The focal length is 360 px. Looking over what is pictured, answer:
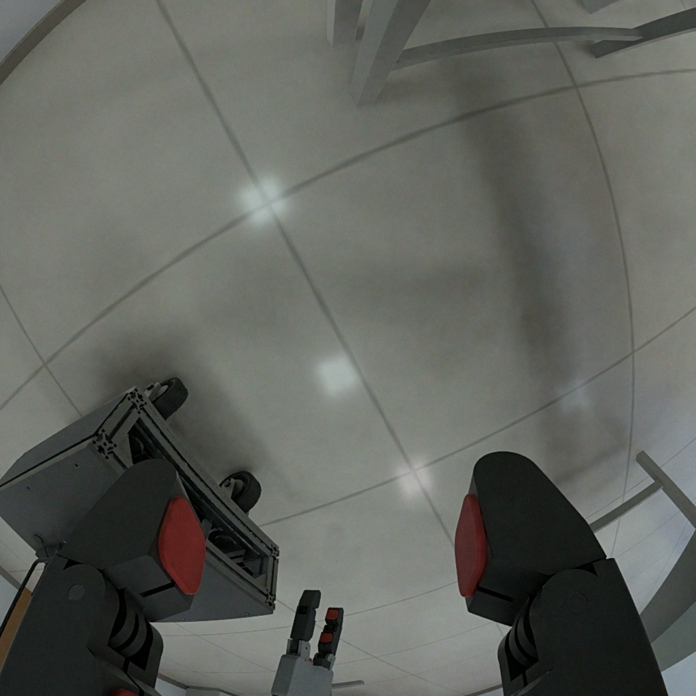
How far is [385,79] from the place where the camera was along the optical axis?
1.507ft

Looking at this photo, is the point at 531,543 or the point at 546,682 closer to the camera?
the point at 546,682

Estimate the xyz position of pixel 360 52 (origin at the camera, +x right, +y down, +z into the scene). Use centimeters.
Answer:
(1.8, -42.1, 38.6)

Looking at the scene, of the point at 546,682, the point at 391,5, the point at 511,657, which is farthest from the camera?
the point at 391,5

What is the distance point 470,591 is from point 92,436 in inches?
21.33

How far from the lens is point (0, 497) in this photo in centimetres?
45.1

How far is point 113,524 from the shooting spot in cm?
9.0

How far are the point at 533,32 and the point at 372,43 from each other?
34.4 centimetres

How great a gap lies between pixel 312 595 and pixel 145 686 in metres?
0.824

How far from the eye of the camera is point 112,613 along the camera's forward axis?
0.065m

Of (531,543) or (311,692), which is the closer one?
(531,543)

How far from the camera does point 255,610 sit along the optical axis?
58.6cm

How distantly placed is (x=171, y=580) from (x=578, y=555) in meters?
0.127

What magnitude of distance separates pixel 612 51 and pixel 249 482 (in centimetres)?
143.8

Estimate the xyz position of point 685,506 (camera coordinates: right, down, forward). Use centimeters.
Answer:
(121.2, 56.8, 77.6)

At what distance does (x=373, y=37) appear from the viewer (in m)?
0.312

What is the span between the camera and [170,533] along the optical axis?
0.311ft

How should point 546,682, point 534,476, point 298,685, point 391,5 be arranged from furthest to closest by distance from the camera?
1. point 298,685
2. point 391,5
3. point 534,476
4. point 546,682

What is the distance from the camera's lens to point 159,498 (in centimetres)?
10.3

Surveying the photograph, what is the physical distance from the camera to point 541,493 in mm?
98

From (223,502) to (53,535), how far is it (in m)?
0.403

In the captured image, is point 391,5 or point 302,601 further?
point 302,601

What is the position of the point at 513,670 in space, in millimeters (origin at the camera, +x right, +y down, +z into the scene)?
(49, 96, 67)
